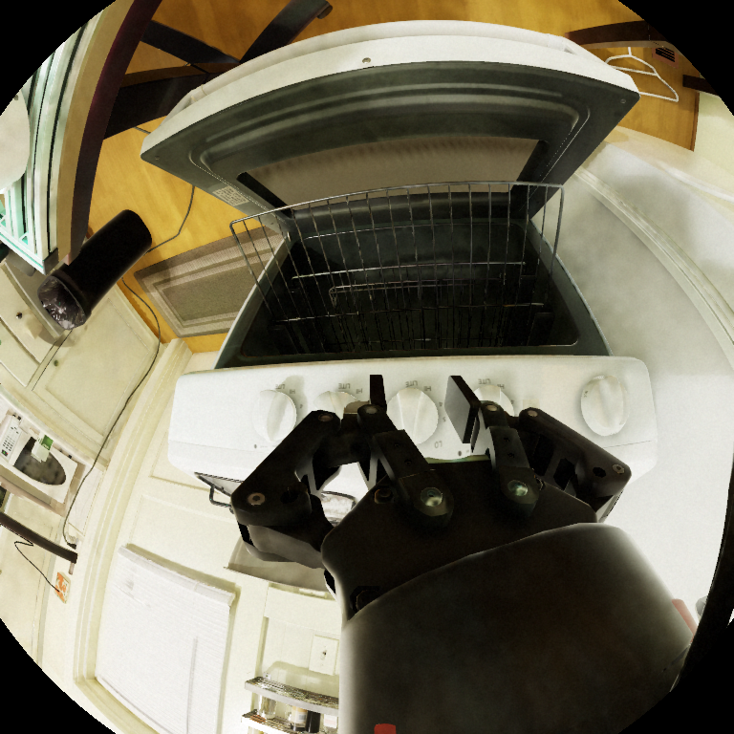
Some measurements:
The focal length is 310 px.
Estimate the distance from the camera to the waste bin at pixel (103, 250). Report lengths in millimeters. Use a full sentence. The waste bin at pixel (103, 250) is at a depth of 815 mm.
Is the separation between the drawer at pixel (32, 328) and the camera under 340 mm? No.
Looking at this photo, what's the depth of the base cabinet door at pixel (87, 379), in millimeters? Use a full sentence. The base cabinet door at pixel (87, 379) sits 1042 mm from the camera.
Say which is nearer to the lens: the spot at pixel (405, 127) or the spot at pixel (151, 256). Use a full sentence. Looking at the spot at pixel (405, 127) and the spot at pixel (151, 256), the camera sits closer to the spot at pixel (405, 127).
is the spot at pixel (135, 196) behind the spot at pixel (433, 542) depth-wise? Yes.
